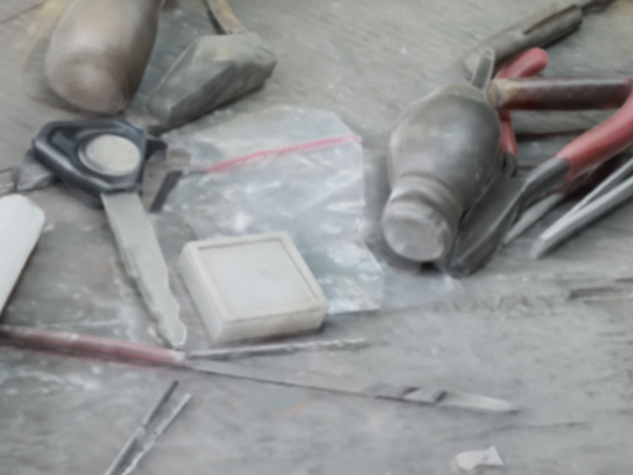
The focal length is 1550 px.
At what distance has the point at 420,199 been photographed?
0.430 m

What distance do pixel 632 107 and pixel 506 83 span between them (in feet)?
0.130

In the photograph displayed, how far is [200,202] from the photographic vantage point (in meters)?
0.443

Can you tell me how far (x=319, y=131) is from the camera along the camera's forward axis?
47.9cm

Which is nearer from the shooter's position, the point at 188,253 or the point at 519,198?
the point at 188,253

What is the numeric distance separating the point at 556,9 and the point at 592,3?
2.3cm

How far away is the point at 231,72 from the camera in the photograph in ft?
1.545

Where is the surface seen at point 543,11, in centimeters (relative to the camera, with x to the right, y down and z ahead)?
(7.9, -7.8, 54.0)

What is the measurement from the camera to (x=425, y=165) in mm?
443

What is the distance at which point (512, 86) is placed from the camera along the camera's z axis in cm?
48.1

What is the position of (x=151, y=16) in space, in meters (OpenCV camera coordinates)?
(-0.050, -0.068, 0.474)

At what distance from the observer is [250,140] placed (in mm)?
468

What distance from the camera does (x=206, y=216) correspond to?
17.29 inches

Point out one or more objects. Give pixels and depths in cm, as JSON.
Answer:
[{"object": "red-handled pliers", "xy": [487, 231], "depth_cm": 44.6}]

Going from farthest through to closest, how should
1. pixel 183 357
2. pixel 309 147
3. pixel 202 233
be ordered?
pixel 309 147 → pixel 202 233 → pixel 183 357

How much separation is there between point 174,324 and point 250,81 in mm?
107

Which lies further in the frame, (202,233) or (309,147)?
(309,147)

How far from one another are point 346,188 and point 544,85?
0.075 metres
